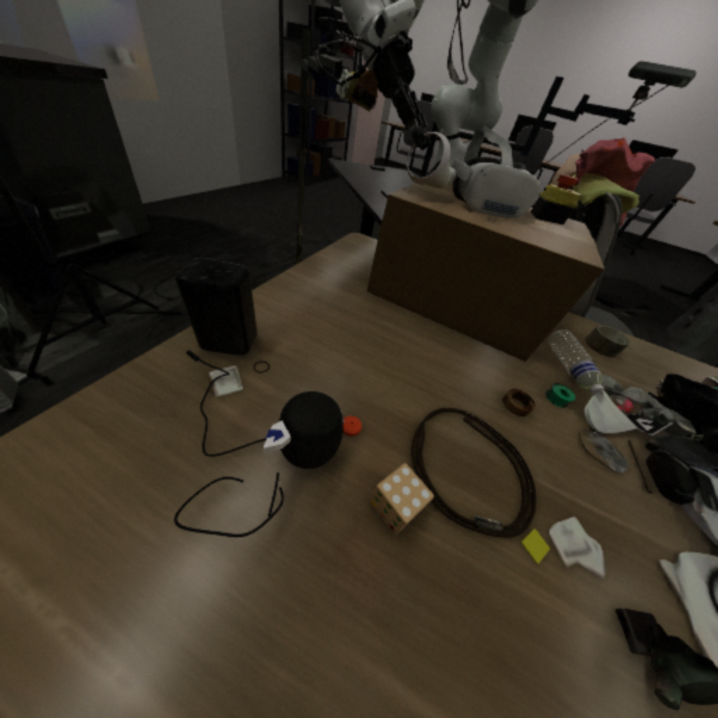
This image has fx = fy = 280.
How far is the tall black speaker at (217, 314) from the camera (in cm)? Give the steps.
True size ≈ 17.3 cm
Edges: (210, 259), (222, 353)
Size in pixels = √((222 - 210)² + (353 - 259)²) = 95 px
Distance = focal length · true size / size in pixels = 280 · 17.3 / 95 = 51.0 cm
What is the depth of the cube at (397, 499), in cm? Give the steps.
True size ≈ 7.6 cm
Edges: (380, 515), (420, 480)
Size in pixels = √((420 - 380)² + (515 - 480)²) = 53 px
Distance = focal length · true size / size in pixels = 280 · 7.6 / 53 = 40.2 cm
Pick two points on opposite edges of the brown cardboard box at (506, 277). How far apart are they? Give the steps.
True size ≈ 46.4 cm
Edges: (378, 238), (578, 299)
Size in pixels = √((578 - 378)² + (299 - 238)²) = 209 px
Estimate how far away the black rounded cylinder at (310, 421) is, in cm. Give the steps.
True size ≈ 10.7 cm
Edges: (292, 463), (323, 392)
Size in pixels = √((323 - 292)² + (463 - 392)²) = 77 px
Distance = focal length · true size / size in pixels = 280 · 10.7 / 77 = 38.9 cm
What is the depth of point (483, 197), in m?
0.652
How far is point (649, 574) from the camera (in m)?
0.415
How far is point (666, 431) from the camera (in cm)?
63.1
